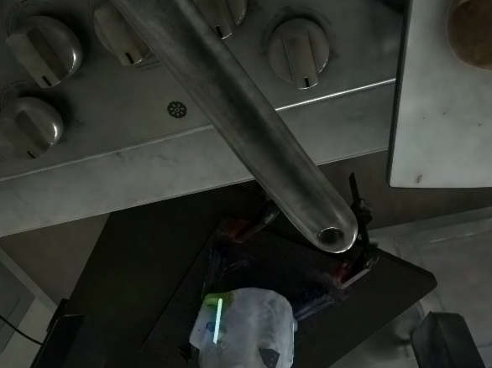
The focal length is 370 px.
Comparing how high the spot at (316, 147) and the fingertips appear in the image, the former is higher.
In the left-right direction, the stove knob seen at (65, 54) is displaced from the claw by 13.8cm left.
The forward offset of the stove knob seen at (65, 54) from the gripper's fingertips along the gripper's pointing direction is 18.5cm.
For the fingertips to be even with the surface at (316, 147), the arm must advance 22.2cm.
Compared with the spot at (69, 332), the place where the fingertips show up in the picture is higher.
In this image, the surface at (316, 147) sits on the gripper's right.
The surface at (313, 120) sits 23.4cm from the gripper's fingertips.
